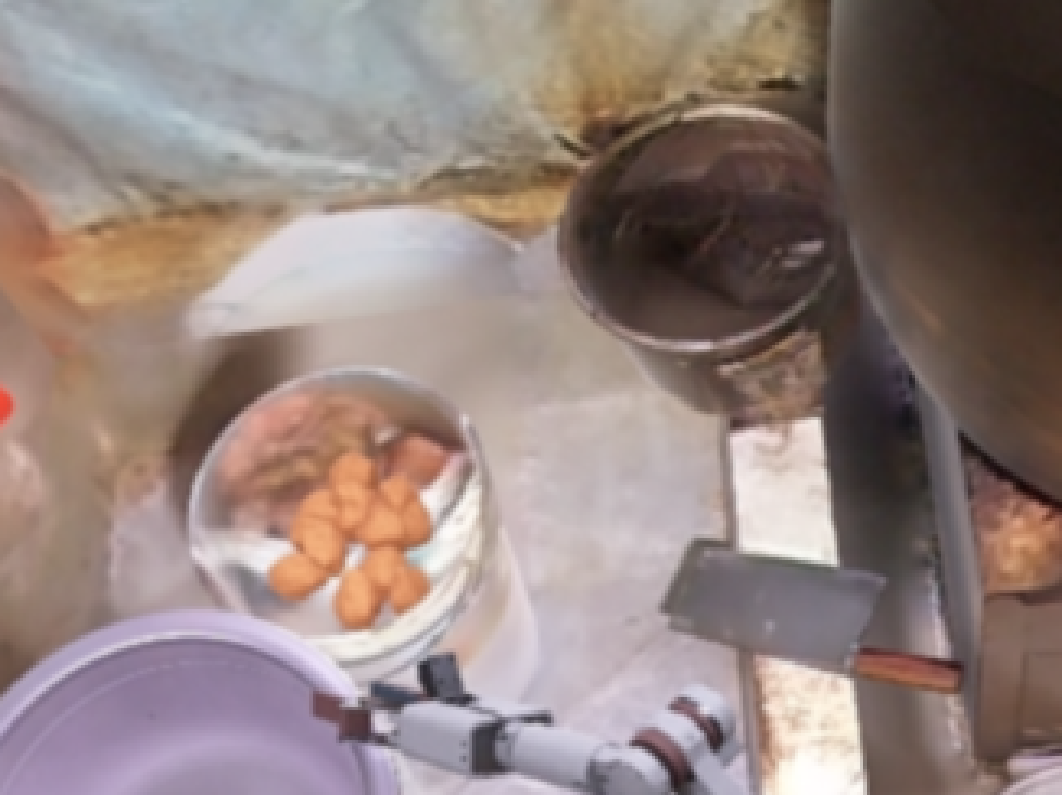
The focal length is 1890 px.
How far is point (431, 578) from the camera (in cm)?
180.0
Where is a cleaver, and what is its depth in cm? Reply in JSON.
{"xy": [750, 591], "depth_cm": 185.4}
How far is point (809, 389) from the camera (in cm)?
193.7
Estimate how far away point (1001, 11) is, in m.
1.219
